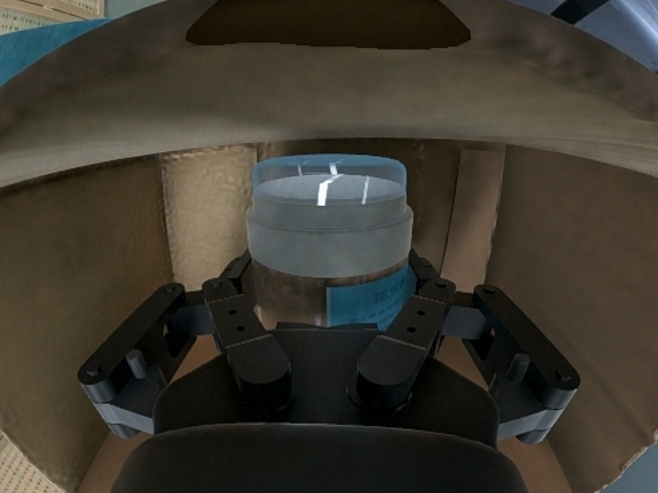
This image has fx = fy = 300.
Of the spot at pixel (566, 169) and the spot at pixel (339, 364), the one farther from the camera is the spot at pixel (566, 169).
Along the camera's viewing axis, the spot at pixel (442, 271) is 18 centimeters out.
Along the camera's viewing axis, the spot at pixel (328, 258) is 10 centimeters out.
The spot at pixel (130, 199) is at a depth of 13 centimeters.
